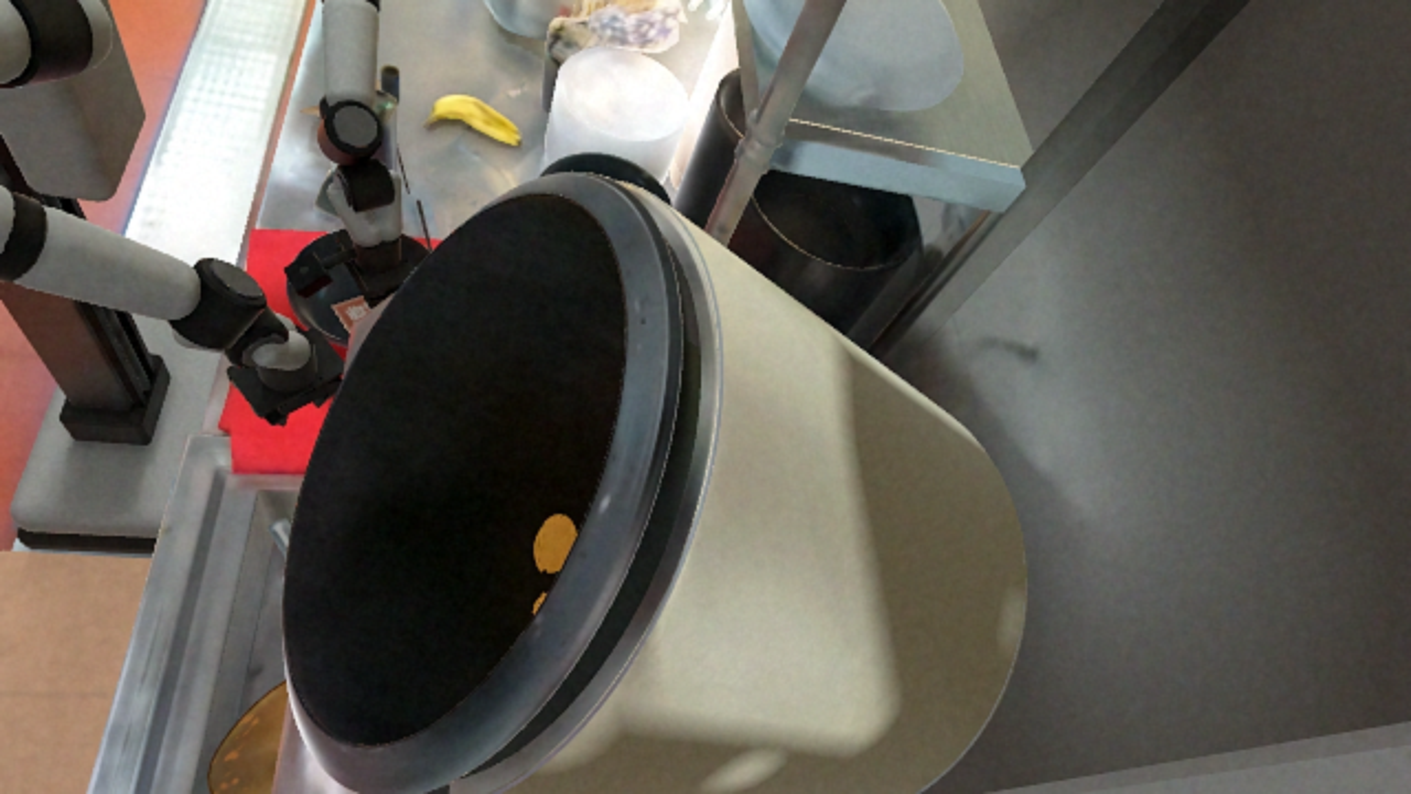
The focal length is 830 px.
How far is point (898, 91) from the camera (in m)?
0.73
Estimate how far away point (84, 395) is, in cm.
145.3
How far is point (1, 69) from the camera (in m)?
0.63
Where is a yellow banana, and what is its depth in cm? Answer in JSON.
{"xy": [475, 106], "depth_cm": 136.5}
